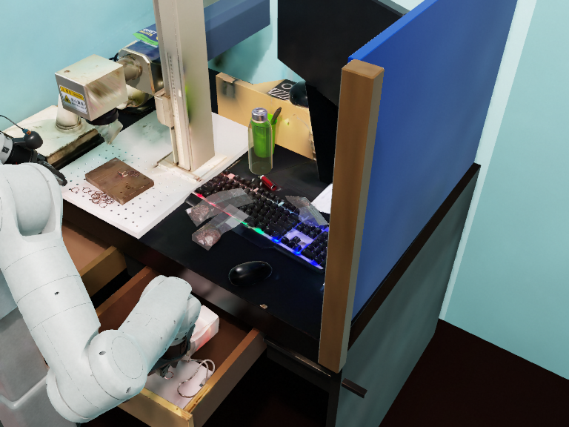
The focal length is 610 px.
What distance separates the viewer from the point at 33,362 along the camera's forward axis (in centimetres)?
129.9

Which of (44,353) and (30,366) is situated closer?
(44,353)

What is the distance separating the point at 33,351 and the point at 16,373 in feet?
0.177

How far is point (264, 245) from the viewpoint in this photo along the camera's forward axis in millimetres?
1449

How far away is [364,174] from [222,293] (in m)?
0.594

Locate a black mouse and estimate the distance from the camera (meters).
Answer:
[245, 273], 1.349 meters

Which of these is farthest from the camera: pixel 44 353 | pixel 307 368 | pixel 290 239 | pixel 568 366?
pixel 568 366

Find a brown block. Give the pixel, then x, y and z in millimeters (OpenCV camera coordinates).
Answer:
(132, 188), at (-392, -64, 1560)

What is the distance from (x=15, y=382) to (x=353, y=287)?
75.3cm

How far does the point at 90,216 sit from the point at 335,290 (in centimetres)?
76.7

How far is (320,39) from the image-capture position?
54.77 inches

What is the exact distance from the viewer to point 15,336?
4.014ft

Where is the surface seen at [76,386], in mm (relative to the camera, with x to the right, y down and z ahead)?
(-279, 233, 815)

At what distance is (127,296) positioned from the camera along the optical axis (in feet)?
4.863

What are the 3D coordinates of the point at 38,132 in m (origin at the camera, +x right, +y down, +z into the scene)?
(-0.678, -0.224, 1.671)

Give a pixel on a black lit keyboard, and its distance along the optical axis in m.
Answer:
(278, 224), 1.490 m

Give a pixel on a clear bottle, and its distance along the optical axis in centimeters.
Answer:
(258, 150), 160.9 centimeters

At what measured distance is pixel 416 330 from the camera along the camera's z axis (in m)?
1.865

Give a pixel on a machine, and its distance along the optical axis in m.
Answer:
(211,25), 1.633 m

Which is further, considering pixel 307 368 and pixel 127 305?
pixel 127 305

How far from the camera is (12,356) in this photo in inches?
48.78

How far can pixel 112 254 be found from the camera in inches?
61.71
